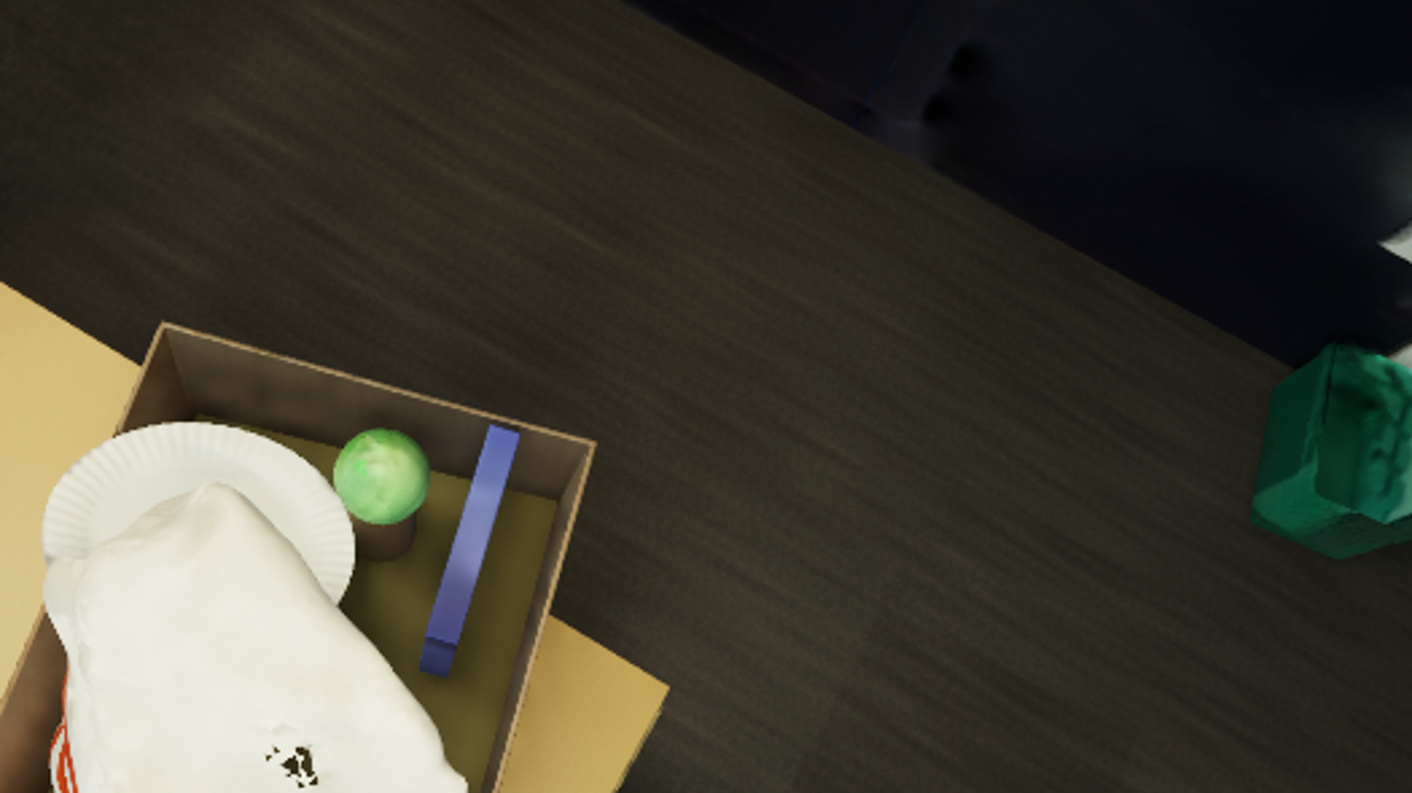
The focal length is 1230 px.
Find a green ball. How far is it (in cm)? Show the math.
Pixel: (394, 482)
Endpoints: (333, 477), (429, 477)
Size in the image = 429 - 333 = 96 px
True size ≈ 7.7 cm
Depth = focal length * true size / size in the image = 1230 * 7.7 / 96 = 98.7 cm
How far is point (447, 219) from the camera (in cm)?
222.5
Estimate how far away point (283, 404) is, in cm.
111.0
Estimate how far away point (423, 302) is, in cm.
216.5
